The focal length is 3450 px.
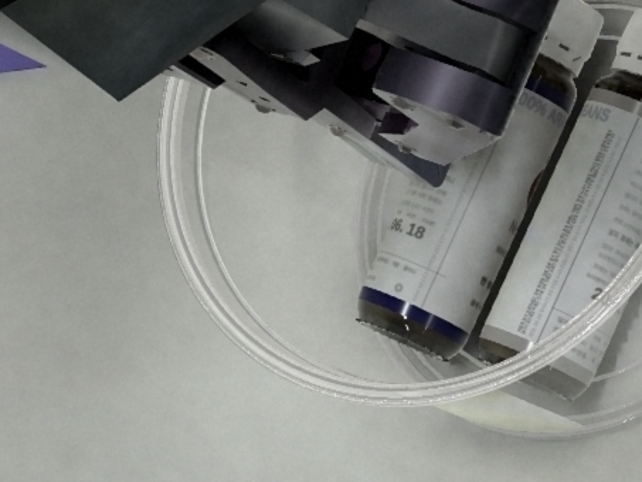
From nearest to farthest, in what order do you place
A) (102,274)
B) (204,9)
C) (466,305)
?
(204,9), (466,305), (102,274)

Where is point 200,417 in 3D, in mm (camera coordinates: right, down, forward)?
(-26, 38, 740)

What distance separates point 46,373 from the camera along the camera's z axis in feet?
2.50

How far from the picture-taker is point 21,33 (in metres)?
0.53

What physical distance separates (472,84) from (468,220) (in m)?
0.14

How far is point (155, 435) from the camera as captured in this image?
744mm

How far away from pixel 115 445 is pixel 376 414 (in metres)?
0.06

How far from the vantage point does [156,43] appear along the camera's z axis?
1.777ft

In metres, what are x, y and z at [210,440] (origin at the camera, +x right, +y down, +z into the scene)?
(-0.024, 0.042, 0.737)

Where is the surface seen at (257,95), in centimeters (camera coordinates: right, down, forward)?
(-1.1, -2.5, 60.1)

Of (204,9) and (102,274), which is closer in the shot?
(204,9)

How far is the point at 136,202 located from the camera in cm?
76.4

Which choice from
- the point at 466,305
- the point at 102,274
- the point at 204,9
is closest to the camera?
the point at 204,9

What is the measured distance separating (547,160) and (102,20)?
194 mm

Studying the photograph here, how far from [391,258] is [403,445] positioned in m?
0.04

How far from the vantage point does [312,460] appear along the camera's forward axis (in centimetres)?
72.4

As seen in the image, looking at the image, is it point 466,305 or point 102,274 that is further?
point 102,274

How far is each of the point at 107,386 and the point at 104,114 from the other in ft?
0.21

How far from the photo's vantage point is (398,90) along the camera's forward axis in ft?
1.85

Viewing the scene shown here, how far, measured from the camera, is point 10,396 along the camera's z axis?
765mm

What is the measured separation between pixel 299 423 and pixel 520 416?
0.235ft

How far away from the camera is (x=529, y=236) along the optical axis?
68.9cm
